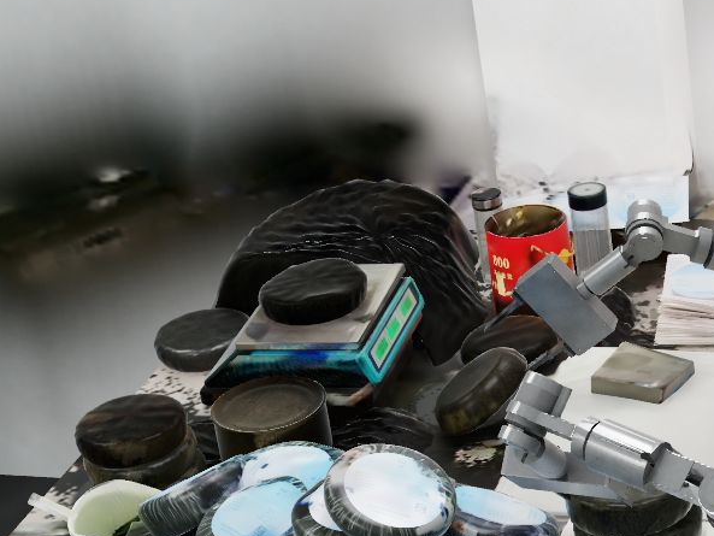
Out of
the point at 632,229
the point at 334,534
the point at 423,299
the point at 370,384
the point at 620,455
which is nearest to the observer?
the point at 620,455

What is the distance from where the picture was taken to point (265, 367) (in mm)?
3781

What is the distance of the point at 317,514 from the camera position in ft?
10.006

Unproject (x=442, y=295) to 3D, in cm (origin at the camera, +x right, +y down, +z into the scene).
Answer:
(16.8, 5.4, 413.5)

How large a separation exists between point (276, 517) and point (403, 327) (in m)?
0.790

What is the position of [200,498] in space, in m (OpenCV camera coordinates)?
(-0.247, 0.363, 3.314)

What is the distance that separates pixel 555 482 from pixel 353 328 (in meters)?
0.862

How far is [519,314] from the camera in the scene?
4.037m

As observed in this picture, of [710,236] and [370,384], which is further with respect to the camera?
[370,384]

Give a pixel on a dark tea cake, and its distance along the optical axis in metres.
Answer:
(496,382), 3.615 metres

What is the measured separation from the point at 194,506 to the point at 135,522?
0.805ft

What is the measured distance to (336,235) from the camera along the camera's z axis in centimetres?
421.1

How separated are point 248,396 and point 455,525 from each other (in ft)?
2.024

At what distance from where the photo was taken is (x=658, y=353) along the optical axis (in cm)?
377.2

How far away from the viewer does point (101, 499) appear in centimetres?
353.7

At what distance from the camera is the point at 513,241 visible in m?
3.975

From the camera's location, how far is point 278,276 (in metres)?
3.918

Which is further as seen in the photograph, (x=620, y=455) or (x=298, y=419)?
(x=298, y=419)
